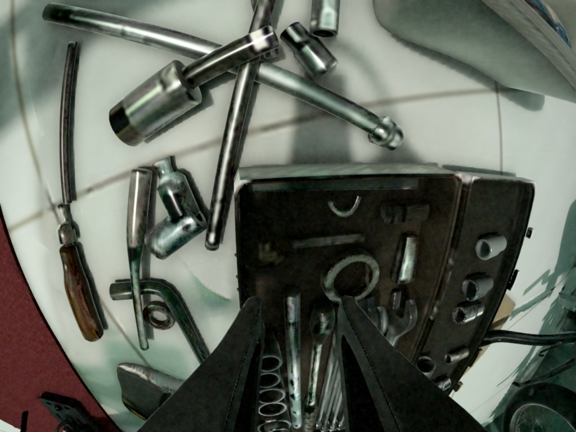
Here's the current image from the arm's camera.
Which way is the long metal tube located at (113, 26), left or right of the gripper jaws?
Looks like left.
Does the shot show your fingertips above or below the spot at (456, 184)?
The fingertips appear below the spot at (456, 184) in the shot.
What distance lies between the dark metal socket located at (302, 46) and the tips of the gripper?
About 15.0 cm from the dark metal socket located at (302, 46).
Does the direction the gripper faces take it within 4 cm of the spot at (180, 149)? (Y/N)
N
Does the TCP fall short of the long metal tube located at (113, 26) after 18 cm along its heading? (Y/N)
N
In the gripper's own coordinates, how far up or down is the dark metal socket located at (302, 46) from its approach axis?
The up/down move of the end effector in its own frame that lines it up with the dark metal socket located at (302, 46) is 9.5 cm up.
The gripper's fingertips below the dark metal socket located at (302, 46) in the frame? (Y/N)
Y.
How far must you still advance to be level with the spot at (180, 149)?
I'd say 10.6 cm.
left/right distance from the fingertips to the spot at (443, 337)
Roughly 18.2 cm to the right.
